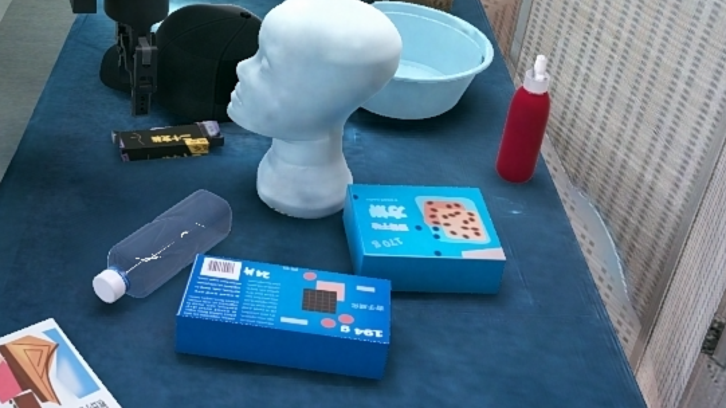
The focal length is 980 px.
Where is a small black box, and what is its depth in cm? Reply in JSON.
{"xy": [172, 148], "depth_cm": 127.2}
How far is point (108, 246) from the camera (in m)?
1.114
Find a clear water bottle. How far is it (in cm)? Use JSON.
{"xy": [183, 243], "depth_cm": 106.3}
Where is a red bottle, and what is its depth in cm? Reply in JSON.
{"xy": [526, 145], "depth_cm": 130.0}
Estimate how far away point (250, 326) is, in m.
0.965
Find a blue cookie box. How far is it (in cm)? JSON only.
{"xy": [277, 332], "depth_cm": 96.7}
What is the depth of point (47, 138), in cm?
128.2
